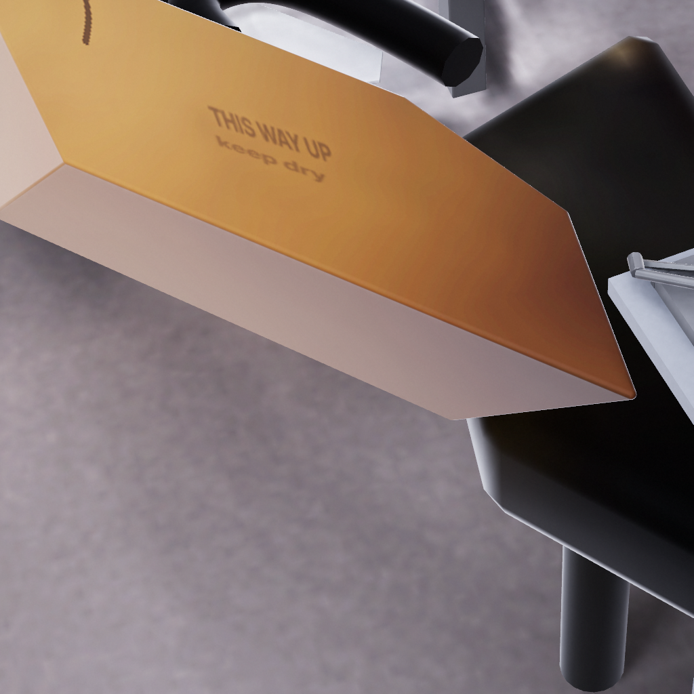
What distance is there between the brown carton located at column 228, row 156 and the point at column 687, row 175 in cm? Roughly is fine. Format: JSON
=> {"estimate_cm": 40}
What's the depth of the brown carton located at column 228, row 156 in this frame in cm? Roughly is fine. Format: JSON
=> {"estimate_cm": 128}
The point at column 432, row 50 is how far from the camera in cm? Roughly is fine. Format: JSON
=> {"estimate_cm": 140}
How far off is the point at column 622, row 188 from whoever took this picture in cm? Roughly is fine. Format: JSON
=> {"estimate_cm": 151}
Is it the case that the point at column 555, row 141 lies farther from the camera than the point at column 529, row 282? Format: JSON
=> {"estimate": true}
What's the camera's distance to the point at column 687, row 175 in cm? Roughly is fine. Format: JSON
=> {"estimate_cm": 151}
